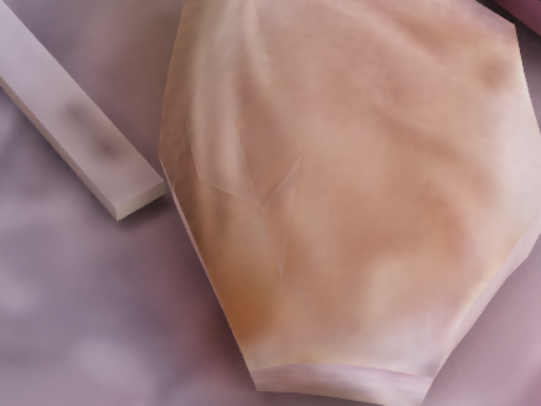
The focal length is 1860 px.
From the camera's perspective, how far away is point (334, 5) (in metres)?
0.340

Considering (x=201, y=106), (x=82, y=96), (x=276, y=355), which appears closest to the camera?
(x=276, y=355)

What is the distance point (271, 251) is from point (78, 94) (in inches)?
2.46

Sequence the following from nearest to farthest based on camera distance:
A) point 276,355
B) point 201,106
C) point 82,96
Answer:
point 276,355 → point 201,106 → point 82,96

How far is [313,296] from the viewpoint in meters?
0.319

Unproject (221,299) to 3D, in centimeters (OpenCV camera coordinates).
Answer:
(-0.9, 1.7, 32.6)

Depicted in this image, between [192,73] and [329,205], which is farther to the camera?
[192,73]

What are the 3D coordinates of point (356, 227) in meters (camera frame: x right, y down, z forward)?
(0.015, 0.004, 0.320)

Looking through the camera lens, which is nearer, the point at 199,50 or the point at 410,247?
the point at 410,247

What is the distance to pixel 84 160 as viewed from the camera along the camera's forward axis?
1.163 ft

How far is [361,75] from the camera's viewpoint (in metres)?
0.330

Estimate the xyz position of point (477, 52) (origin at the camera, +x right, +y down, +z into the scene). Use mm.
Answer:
(38, -28, 343)

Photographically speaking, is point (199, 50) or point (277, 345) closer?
point (277, 345)

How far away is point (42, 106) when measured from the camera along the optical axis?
363 mm

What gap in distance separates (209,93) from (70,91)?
1.53 inches

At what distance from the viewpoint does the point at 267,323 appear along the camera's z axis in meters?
0.319

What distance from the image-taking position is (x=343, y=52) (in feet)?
1.086

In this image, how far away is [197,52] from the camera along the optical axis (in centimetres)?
34.7

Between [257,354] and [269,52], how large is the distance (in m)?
0.055

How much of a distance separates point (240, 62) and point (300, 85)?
1.4 cm

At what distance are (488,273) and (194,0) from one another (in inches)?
3.23

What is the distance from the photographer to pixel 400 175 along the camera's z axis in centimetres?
32.3
